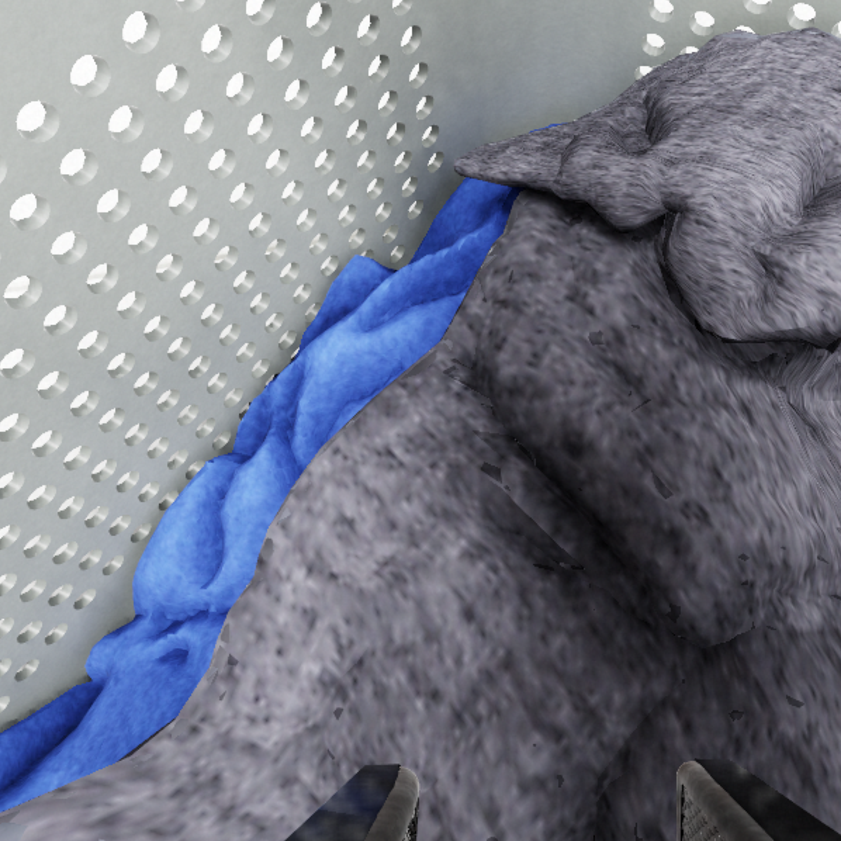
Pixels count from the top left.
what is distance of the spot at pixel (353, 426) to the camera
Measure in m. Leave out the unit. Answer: 0.163
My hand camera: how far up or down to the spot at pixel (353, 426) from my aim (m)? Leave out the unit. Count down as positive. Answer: -0.044
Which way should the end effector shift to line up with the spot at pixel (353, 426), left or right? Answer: left
